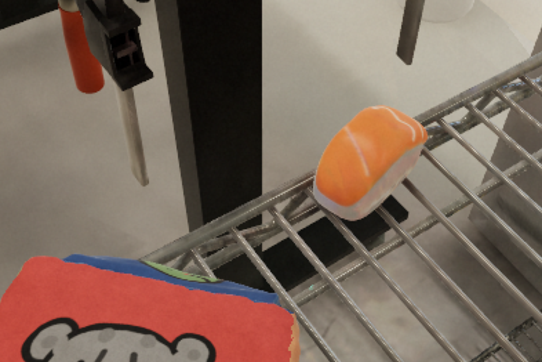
Q: What would a ruler say the orange sushi toy at pixel column 355, row 188 is, lengthwise (inches)? Answer in JSON.
A: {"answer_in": 2.2}
